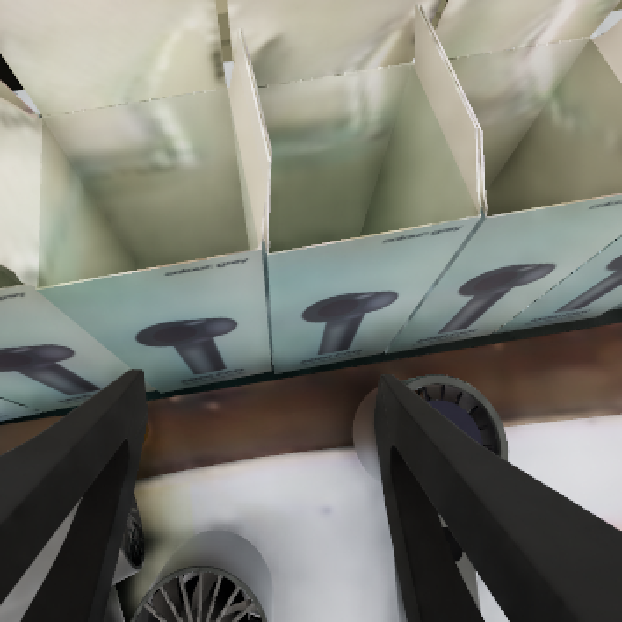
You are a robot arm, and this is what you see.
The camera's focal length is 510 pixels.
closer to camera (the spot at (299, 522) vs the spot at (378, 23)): the spot at (378, 23)
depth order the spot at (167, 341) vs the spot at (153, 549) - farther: the spot at (153, 549)
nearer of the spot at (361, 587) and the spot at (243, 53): the spot at (243, 53)
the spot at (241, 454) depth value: 30 cm
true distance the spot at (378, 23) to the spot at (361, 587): 26 cm
